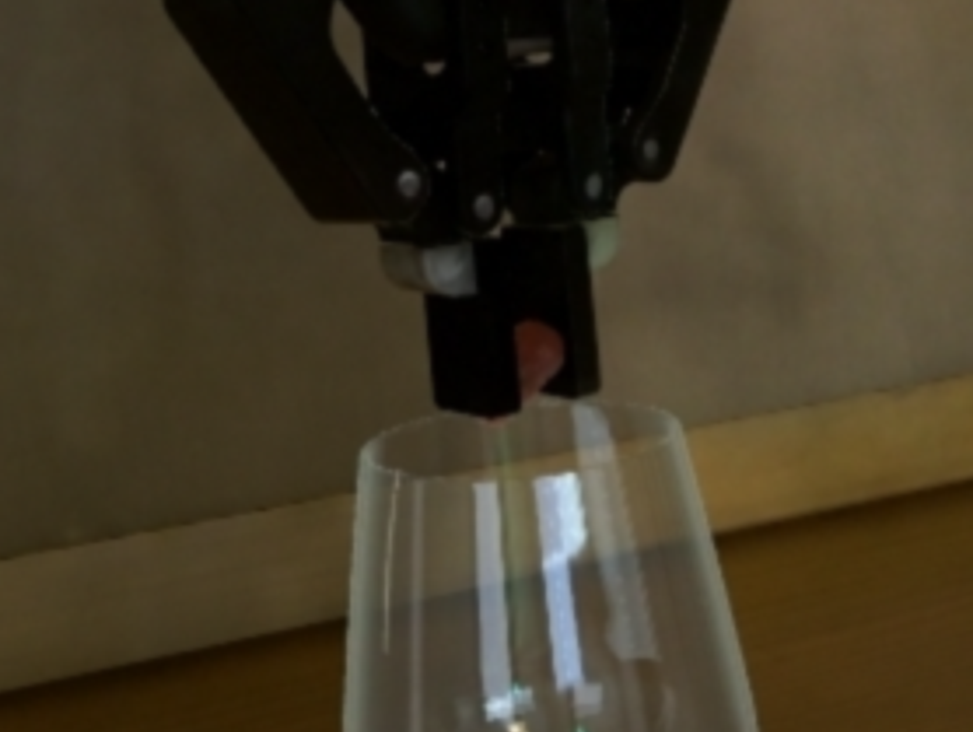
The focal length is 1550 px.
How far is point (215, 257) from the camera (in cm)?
53.5
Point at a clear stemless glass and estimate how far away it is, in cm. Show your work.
Pixel: (509, 586)
Endpoints: (343, 714), (741, 659)
Span in pixels = sqrt((741 - 343)^2 + (714 - 659)^2) = 402 px
Physical span ≈ 8.3 cm
Distance = focal length * physical span / span in pixels = 1550 * 8.3 / 402 = 32.0 cm
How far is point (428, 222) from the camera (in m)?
0.305
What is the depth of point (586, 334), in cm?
32.8
